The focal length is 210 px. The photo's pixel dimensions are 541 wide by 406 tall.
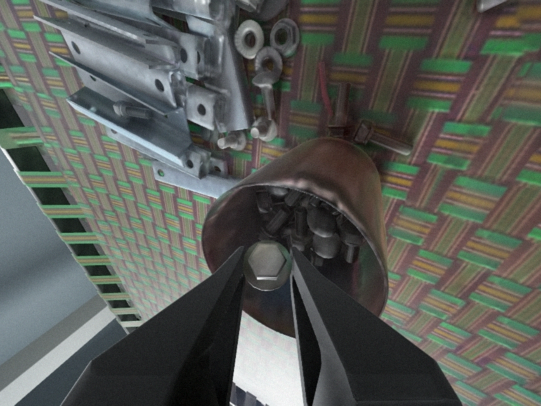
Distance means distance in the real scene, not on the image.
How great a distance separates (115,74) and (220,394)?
277 millimetres

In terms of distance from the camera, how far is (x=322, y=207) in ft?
0.484

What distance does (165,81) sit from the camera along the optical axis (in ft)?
0.591

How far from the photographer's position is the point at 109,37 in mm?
199

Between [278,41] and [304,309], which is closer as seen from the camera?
[304,309]

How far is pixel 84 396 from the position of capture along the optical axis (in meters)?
0.035

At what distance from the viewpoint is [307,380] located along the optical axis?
0.077m

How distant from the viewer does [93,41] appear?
174 millimetres

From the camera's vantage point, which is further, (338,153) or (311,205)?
(311,205)

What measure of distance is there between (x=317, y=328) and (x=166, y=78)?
0.213 metres

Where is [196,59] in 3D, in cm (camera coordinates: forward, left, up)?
(17.3, 6.2, 12.0)

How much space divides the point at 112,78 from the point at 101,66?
1.3cm

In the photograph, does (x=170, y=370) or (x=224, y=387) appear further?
(x=224, y=387)

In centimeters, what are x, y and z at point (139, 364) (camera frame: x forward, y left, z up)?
(3.9, 2.5, -3.1)

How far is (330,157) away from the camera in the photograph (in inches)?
5.33

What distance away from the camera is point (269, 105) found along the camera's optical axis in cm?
19.5

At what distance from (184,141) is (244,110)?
83 millimetres
